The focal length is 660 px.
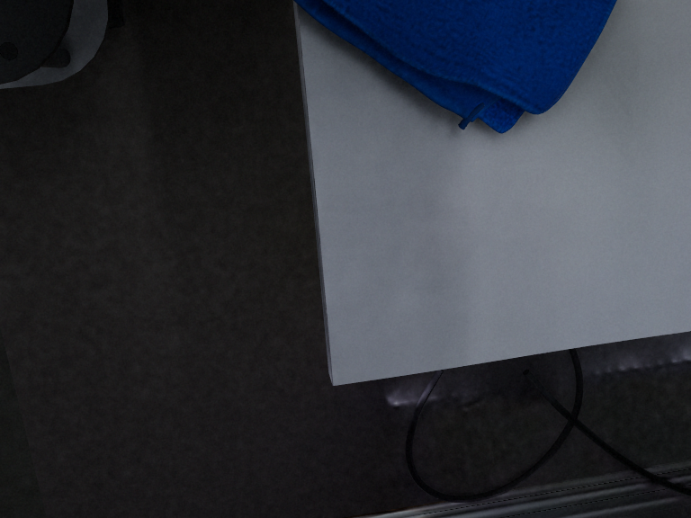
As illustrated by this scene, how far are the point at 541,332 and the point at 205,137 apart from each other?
2.151ft

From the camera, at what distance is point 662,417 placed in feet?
3.81

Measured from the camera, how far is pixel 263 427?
3.441ft

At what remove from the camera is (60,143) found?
893 millimetres

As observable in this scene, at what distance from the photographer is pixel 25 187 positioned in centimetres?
90.1

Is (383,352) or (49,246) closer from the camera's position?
(383,352)

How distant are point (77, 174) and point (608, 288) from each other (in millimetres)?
751

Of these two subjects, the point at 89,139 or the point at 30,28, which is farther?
the point at 89,139

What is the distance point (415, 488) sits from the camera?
1122mm

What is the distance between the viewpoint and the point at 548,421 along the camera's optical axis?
1.13 metres

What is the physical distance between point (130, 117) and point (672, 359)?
957 mm

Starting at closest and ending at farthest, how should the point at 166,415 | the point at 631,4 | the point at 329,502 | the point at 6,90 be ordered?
the point at 631,4, the point at 6,90, the point at 166,415, the point at 329,502

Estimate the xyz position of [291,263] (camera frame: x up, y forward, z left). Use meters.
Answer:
(-0.007, 0.986, 0.081)

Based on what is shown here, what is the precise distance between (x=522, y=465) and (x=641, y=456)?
0.22 metres

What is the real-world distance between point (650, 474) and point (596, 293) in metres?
0.93

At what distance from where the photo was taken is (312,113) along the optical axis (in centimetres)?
32.9

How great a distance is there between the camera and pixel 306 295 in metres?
1.00

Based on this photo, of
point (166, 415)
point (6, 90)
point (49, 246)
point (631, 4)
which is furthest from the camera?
point (166, 415)

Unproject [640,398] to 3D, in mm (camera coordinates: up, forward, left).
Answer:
(-242, 1144, -510)

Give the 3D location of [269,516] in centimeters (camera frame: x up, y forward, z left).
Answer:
(-42.7, 109.3, 12.6)

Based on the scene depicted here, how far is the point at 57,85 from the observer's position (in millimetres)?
874

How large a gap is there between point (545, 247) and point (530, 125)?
68 millimetres

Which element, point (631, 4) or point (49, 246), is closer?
point (631, 4)
